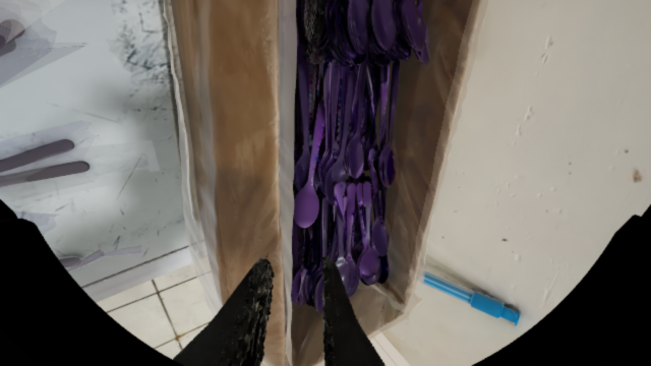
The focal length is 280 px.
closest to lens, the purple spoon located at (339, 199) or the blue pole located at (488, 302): The purple spoon
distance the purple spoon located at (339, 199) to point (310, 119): 9.9 cm
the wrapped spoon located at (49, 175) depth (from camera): 24.6 cm
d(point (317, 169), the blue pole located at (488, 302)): 33.0 cm
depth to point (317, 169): 32.2 cm
